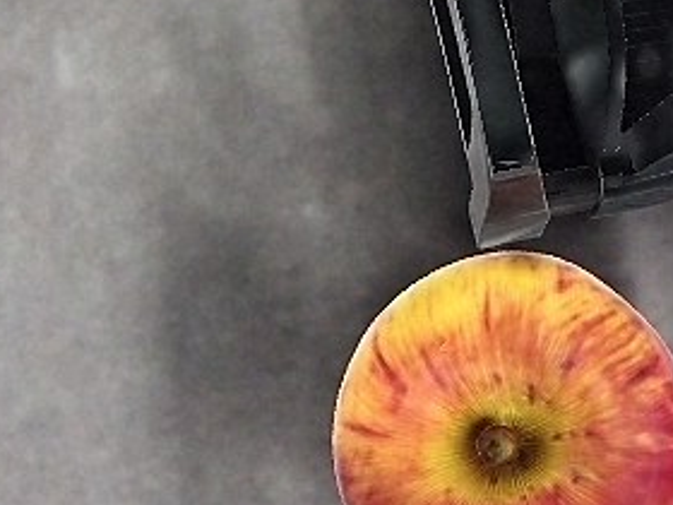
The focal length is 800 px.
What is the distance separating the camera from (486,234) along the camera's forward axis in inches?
6.78

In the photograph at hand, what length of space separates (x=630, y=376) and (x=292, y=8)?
13.8 centimetres

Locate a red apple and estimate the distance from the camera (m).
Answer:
[486,443], 0.125 m

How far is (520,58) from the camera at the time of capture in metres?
0.181

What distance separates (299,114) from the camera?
20.5 centimetres

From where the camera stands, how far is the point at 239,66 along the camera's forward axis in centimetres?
21.0

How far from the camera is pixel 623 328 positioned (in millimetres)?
124

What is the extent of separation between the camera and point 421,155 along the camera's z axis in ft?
0.650

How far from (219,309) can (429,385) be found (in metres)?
0.086

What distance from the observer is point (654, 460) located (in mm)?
118

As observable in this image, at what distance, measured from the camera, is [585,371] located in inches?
4.79

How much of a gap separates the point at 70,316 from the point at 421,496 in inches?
4.74

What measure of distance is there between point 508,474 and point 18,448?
0.142 metres

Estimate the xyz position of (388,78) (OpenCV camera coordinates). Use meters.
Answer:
(0.013, -0.045, 0.203)

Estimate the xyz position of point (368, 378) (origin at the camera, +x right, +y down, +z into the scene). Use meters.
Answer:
(0.005, 0.021, 0.133)
